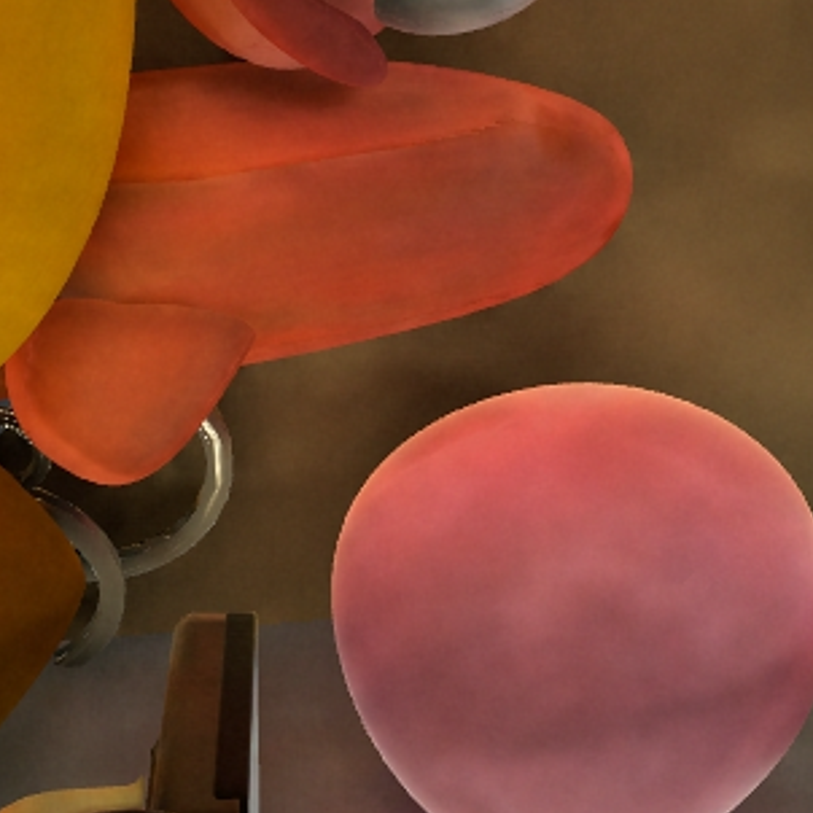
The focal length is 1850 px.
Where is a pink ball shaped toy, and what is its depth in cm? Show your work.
Position in the image: (515, 572)
Endpoints: (366, 730), (809, 508)
Apparent size = √((809 − 366)² + (730 − 508)²) = 496 px
Physical size ≈ 4.0 cm
Distance from the camera = focal length × physical size ÷ apparent size = 1850 × 4.0 ÷ 496 = 14.9 cm
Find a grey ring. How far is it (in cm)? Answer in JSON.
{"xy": [197, 515], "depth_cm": 18.0}
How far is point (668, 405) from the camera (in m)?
0.15
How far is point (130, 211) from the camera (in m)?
0.13
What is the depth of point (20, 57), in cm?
9.8
